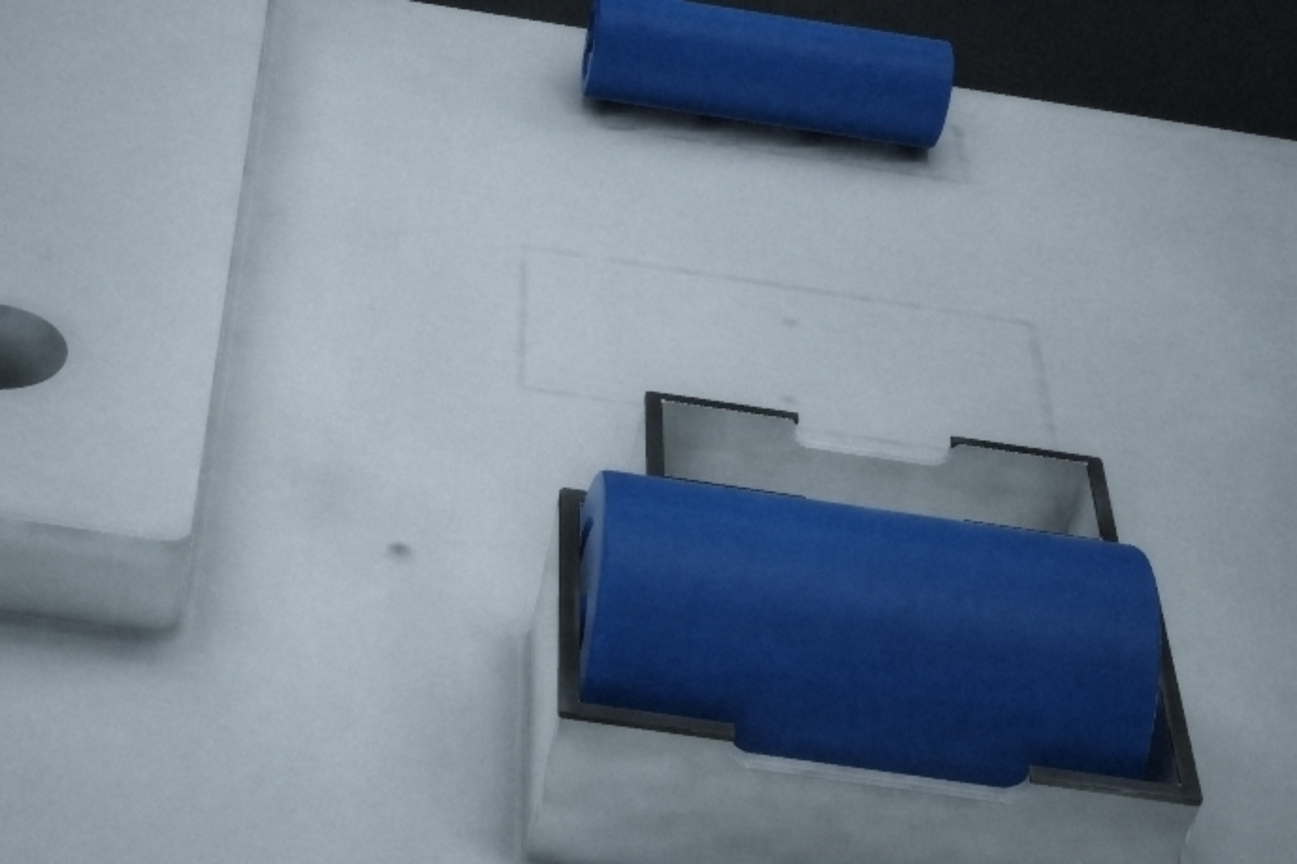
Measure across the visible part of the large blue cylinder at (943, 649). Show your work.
Actual size ≈ 5.9 cm
Edge pixels: (580, 597), (1159, 680)
Size in the image = √((1159 - 580)² + (680 - 597)²) = 585 px
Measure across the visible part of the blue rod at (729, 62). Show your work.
Actual size ≈ 5.1 cm
Edge pixels: (585, 41), (950, 96)
Size in the image = √((950 - 585)² + (96 - 41)²) = 369 px
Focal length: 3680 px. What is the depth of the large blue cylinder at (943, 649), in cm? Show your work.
Distance from the camera = focal length × actual size / size in the image = 3680 × 5.9 / 585 = 37.1 cm
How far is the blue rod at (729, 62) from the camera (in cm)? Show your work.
Distance from the camera = focal length × actual size / size in the image = 3680 × 5.1 / 369 = 50.9 cm
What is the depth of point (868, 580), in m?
0.370
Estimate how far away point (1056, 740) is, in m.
0.370
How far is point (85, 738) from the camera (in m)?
0.378
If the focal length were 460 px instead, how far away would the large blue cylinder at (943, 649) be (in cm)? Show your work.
Distance from the camera = focal length × actual size / size in the image = 460 × 5.9 / 585 = 4.6 cm
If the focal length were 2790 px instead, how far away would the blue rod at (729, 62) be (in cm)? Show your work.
Distance from the camera = focal length × actual size / size in the image = 2790 × 5.1 / 369 = 38.6 cm
